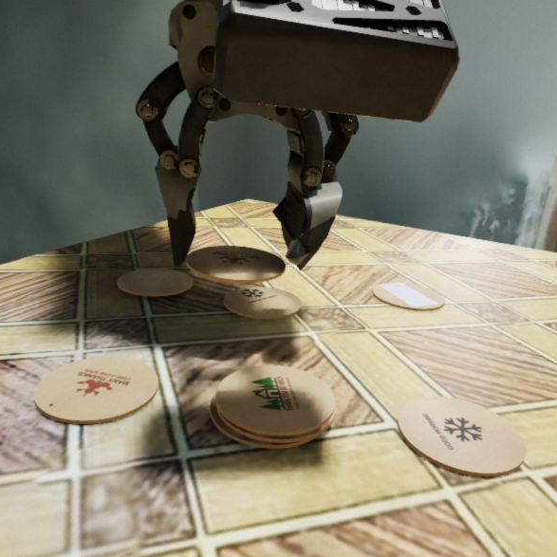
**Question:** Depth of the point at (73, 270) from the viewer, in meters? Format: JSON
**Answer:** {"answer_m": 0.379}

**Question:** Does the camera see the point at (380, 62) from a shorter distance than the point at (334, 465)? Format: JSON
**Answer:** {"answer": true}

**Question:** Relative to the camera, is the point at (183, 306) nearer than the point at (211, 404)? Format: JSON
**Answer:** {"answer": false}

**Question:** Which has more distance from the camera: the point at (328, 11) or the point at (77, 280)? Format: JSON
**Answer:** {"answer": "point at (77, 280)"}

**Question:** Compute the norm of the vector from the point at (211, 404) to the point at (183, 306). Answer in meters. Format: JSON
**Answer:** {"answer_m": 0.119}

